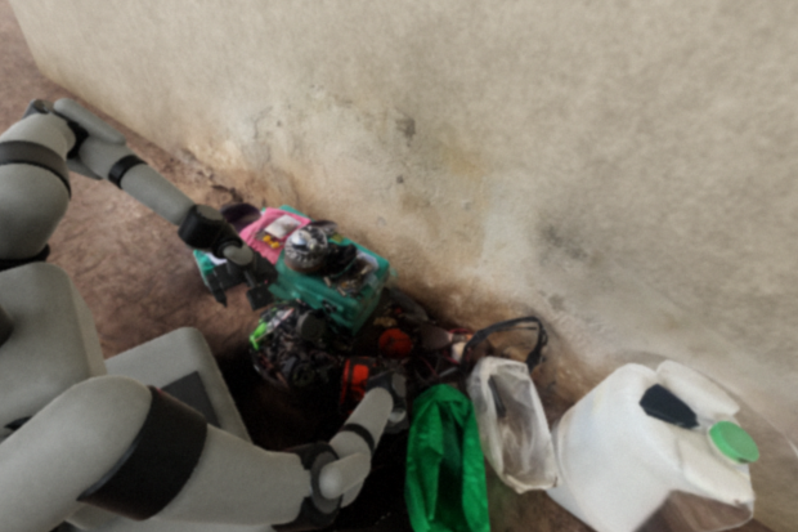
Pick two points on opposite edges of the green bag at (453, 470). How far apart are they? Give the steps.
True span ≈ 18.3 cm
Opposite edges: (406, 475), (484, 468)
Span in pixels = √((484 − 406)² + (475 − 468)²) = 78 px
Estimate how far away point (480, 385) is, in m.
0.955
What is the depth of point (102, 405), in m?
0.285
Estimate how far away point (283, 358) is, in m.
0.975
